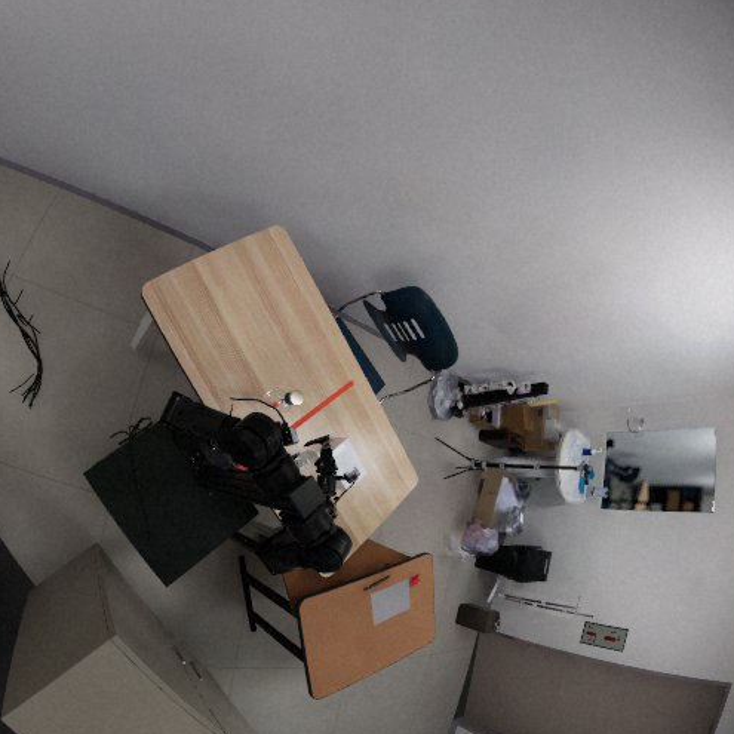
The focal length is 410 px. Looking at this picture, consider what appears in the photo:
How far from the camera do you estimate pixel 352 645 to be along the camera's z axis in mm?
1367

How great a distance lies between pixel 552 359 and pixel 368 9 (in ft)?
7.113

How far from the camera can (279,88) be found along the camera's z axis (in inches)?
41.57

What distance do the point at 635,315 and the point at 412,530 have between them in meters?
1.913

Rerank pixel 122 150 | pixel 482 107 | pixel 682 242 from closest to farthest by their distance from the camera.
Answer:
pixel 482 107 < pixel 682 242 < pixel 122 150

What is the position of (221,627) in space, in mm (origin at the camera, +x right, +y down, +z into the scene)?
(-739, 1316, 1718)

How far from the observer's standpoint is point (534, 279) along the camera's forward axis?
1731 millimetres

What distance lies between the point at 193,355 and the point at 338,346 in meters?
0.560

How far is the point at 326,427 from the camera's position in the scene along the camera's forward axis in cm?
147.6

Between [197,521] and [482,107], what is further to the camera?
[197,521]

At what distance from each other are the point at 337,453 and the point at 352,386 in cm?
29.0

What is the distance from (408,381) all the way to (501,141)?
1860mm

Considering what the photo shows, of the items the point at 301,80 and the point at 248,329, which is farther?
the point at 248,329

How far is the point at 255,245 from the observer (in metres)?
1.403

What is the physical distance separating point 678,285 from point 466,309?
3.548 feet

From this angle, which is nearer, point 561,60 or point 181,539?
point 561,60

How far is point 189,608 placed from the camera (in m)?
1.642

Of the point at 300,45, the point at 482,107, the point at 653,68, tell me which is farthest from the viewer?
the point at 482,107

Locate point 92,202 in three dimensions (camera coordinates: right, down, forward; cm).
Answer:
(-134.6, -86.0, 164.4)

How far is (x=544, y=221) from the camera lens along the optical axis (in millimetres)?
1382

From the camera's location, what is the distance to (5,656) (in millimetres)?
998

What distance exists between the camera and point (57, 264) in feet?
4.965

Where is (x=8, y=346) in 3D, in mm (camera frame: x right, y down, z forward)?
(-1559, -137, 1331)
